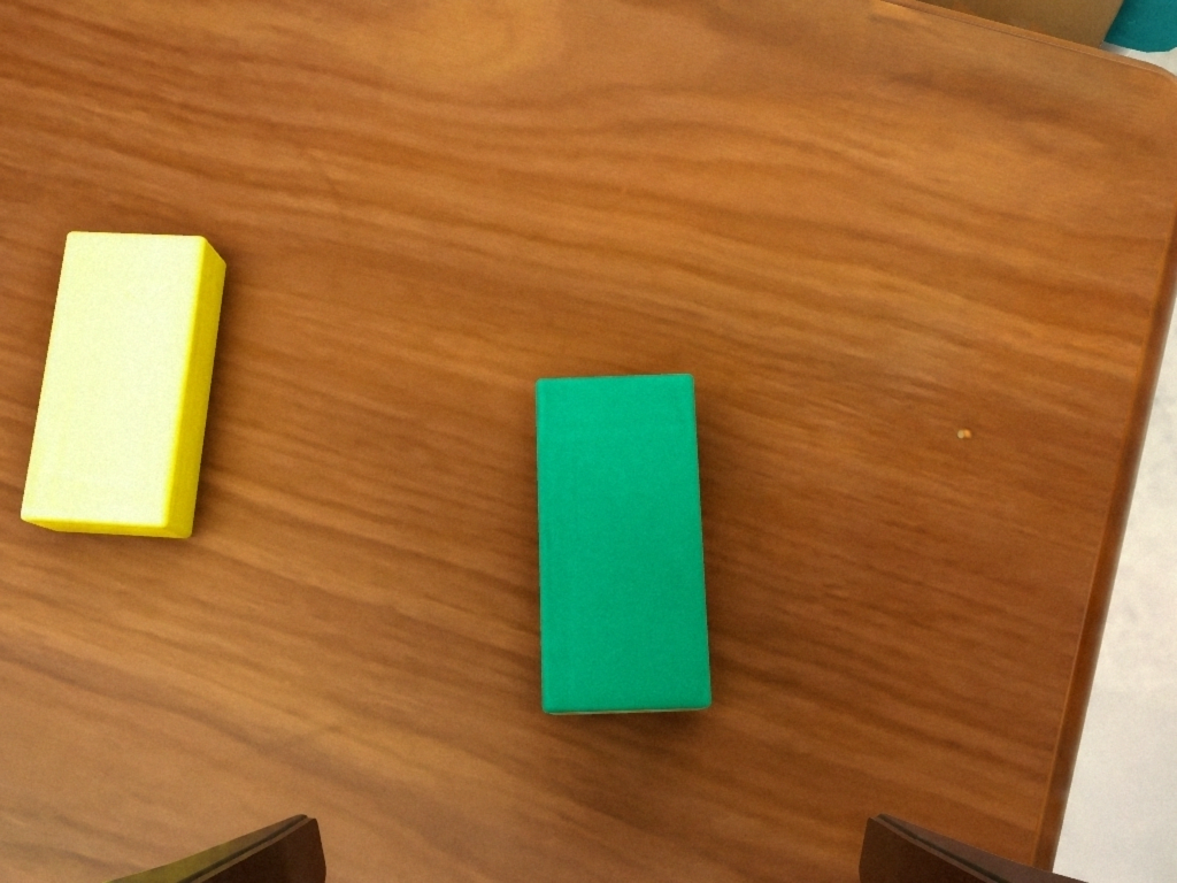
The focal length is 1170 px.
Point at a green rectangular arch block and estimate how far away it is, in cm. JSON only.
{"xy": [606, 608], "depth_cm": 20.4}
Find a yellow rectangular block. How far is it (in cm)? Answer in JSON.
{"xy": [112, 373], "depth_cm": 23.1}
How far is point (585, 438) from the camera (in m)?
0.21
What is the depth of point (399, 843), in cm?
22.5
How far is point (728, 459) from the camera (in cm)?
24.1
